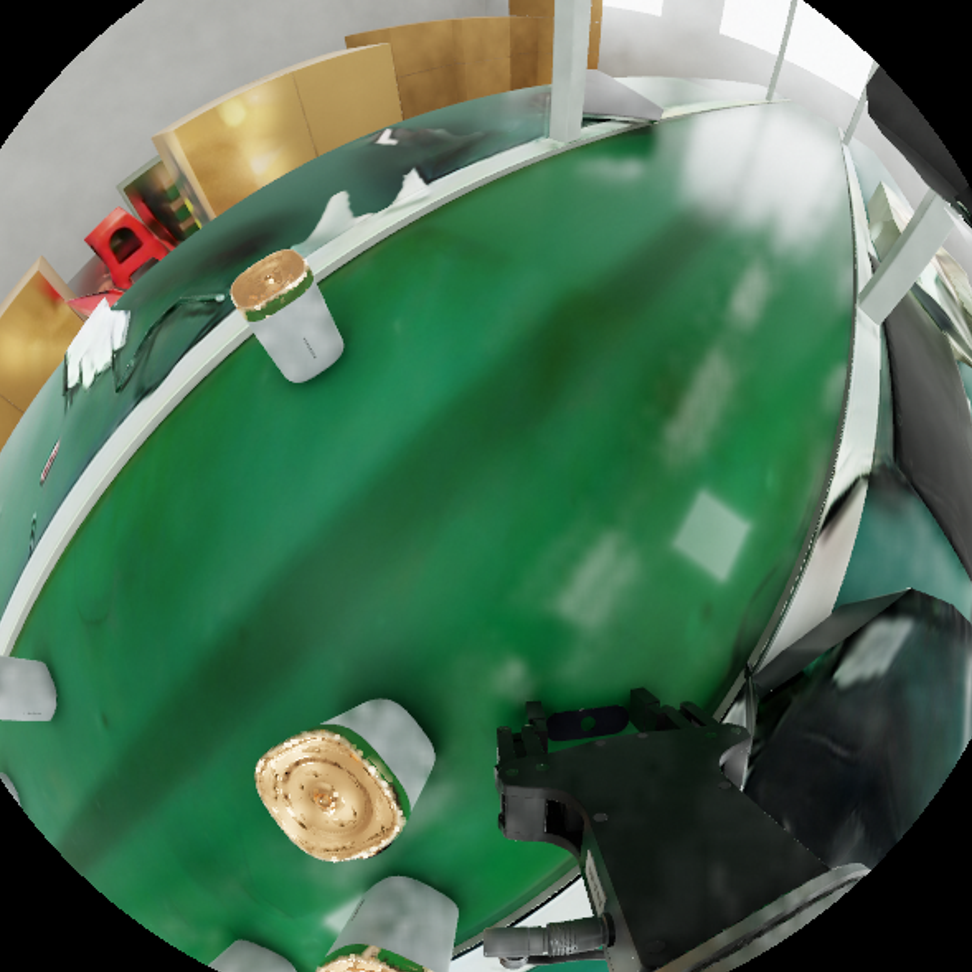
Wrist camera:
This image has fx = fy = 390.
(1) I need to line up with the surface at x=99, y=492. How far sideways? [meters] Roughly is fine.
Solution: 0.37 meters to the left
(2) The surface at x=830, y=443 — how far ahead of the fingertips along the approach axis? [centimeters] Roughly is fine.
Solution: 3 centimeters
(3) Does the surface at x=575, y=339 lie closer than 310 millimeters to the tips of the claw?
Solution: yes
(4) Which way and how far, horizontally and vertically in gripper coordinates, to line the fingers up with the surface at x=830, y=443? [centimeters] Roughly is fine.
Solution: 21 centimeters to the right; 14 centimeters up
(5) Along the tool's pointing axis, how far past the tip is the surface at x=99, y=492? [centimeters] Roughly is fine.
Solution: 3 centimeters
